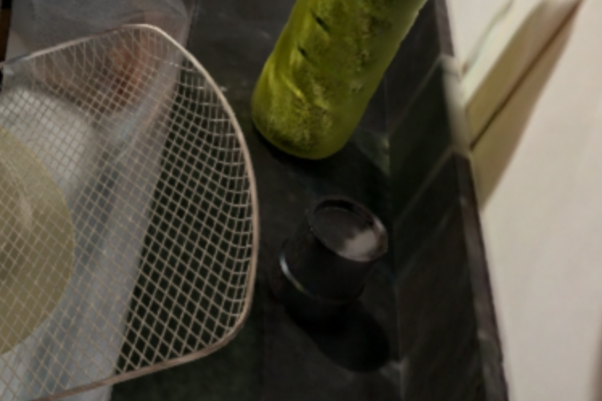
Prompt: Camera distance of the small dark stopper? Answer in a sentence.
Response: The distance between the camera and the small dark stopper comes out to 15.9in.

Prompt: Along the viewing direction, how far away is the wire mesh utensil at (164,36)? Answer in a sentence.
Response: Judging by eye, the wire mesh utensil at (164,36) is 19.7in from the camera.

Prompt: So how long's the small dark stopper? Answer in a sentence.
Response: The longest measurement of the small dark stopper is around 2.2in.

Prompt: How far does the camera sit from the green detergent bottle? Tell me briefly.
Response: The green detergent bottle sits 17.9in from the camera.

